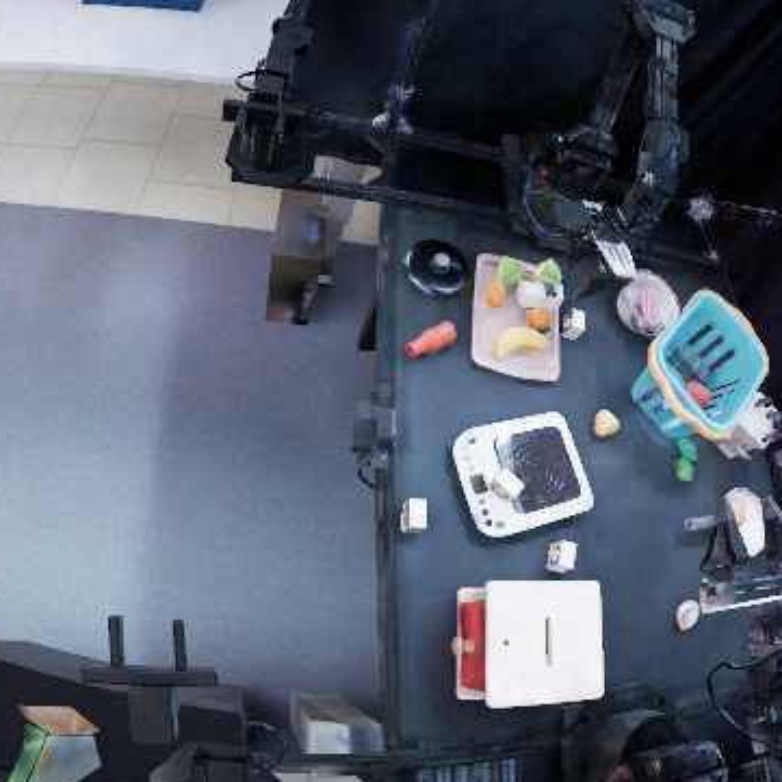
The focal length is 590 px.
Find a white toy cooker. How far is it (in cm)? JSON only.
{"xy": [484, 455], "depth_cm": 78.4}
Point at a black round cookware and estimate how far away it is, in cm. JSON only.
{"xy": [436, 274], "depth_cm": 92.6}
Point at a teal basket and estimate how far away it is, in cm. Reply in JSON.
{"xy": [754, 367], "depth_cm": 94.3}
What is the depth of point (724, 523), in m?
0.527
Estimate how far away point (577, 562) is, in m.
0.785
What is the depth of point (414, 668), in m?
0.646
